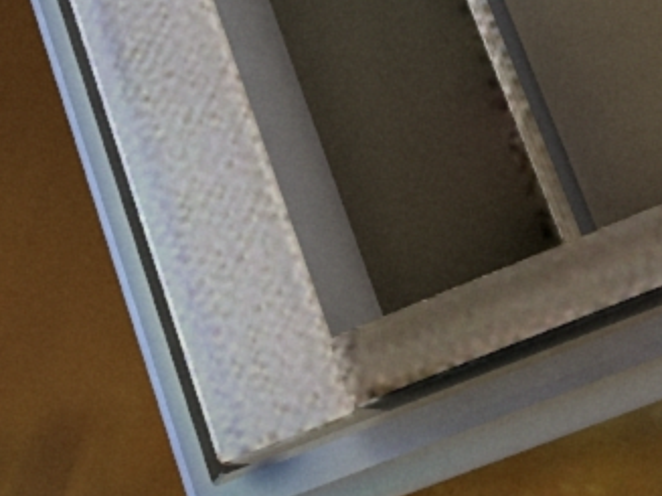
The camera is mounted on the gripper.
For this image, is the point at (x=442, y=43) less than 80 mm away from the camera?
no
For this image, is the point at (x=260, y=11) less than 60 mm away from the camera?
no
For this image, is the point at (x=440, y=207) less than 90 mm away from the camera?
no
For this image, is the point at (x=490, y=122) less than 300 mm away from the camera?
yes
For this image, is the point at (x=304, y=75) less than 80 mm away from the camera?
no
